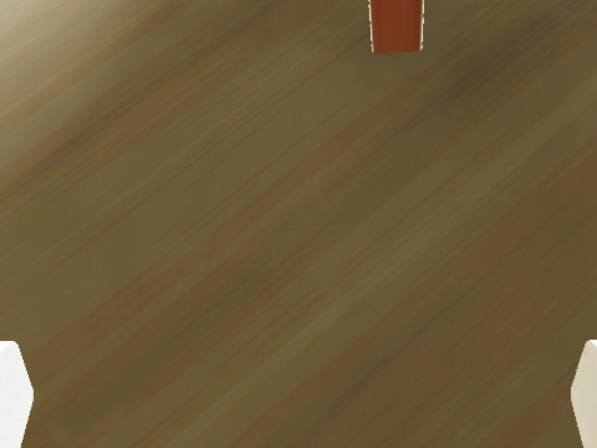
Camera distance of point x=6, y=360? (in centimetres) 10.5
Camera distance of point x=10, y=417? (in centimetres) 10.7
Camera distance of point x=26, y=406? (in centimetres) 11.3
